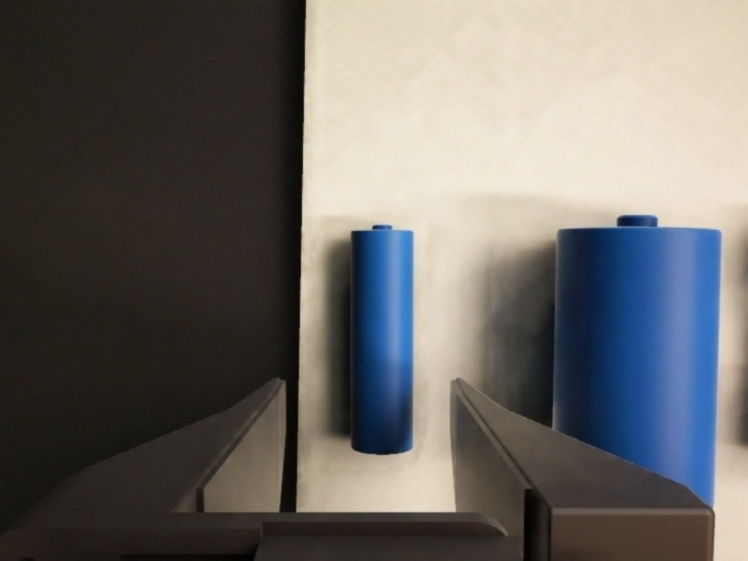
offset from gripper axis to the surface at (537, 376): right: 40 millimeters, up: 3 millimeters
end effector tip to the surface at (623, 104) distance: 91 millimeters
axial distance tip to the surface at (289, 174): 28 millimeters
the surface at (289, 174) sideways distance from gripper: left: 19 millimeters
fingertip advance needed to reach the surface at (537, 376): 17 millimeters
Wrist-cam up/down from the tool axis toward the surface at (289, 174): up
